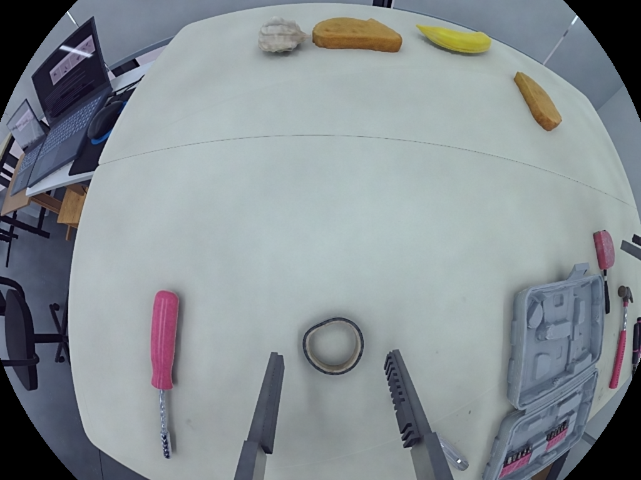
> What depth does the camera see the black tape roll near column 352, row 364 at? (Unit: inches)
approximately 5.8 in
> Looking at this photo, what's the depth of the laptop near column 76, row 137? (Unit: inches)
approximately 11.5 in
> depth from camera for the brown bread slice near column 333, row 34
(Unit: inches)
approximately 9.0 in
> Which has the lower depth value, the grey tool case near column 553, row 332 or the point at column 111, row 120?
the grey tool case near column 553, row 332
> distance camera the pink screwdriver near column 158, row 347
(Unit: inches)
approximately 5.6 in
> In this picture, how far from the camera is the point at column 355, row 146? (Unit: inches)
approximately 8.0 in
> Can you tell how far the point at column 369, row 387 is from the camera? (Unit: inches)
approximately 6.0 in
> What distance separates the point at column 153, row 370 from the camera? (Unit: inches)
approximately 5.5 in
